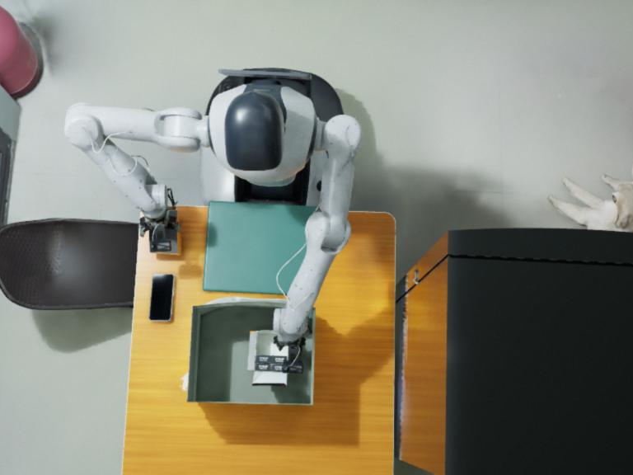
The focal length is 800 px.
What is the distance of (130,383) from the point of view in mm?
2743

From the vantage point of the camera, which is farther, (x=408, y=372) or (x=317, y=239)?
(x=408, y=372)

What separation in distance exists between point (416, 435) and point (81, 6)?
2.636m

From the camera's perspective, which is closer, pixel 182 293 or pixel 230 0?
pixel 182 293

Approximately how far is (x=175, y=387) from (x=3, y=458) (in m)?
1.158

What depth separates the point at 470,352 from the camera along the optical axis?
2001mm

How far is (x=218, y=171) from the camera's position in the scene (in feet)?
10.878

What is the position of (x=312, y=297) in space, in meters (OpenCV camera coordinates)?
(-0.011, 0.180, 2.402)

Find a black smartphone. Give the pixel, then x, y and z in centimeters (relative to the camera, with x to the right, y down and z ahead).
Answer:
(158, 296), at (-54.9, 20.5, 278.7)

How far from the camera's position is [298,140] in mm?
2325

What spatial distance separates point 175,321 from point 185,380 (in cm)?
20.8

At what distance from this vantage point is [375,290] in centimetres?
283.8

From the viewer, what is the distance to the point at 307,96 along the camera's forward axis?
3.423 metres

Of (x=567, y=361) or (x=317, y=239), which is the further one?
(x=317, y=239)

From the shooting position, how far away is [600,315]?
6.669ft

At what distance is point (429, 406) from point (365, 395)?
60.8 centimetres

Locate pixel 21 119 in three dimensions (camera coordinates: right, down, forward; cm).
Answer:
(-135.7, -54.1, 369.7)

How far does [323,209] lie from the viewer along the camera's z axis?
2364mm

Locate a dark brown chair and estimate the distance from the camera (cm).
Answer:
[56,259], 321.5 cm
